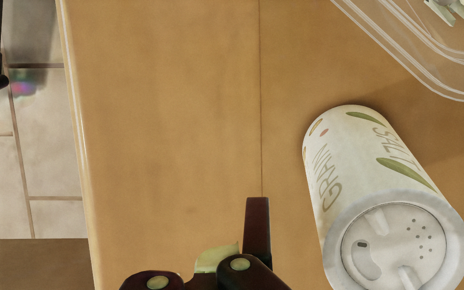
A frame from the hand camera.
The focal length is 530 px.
gripper advance to level with point x=113, y=170:
7.0 cm
hand lateral shift for point x=113, y=170:
Left: 10.0 cm
finger alignment to point x=262, y=46:
Left: 3.3 cm, up: 4.1 cm
